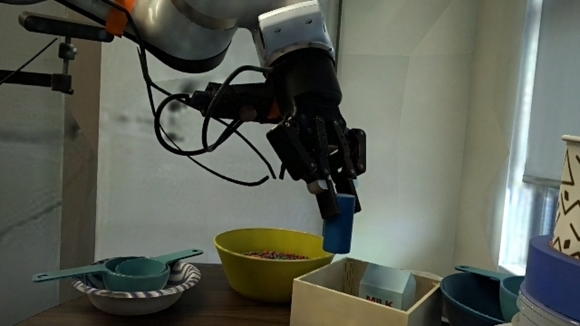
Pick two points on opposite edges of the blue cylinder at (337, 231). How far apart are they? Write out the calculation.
Physical size ≈ 6.1 cm
Edge pixels: (335, 253), (341, 193)
Apparent size = sqrt((341 - 335)^2 + (253 - 193)^2) = 60 px
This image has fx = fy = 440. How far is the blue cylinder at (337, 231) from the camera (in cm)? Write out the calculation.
Distance = focal length * physical size / apparent size = 440 * 6.1 / 60 = 44.7 cm
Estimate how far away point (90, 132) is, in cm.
183.8
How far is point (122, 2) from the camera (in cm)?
51.8
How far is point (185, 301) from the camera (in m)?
0.561
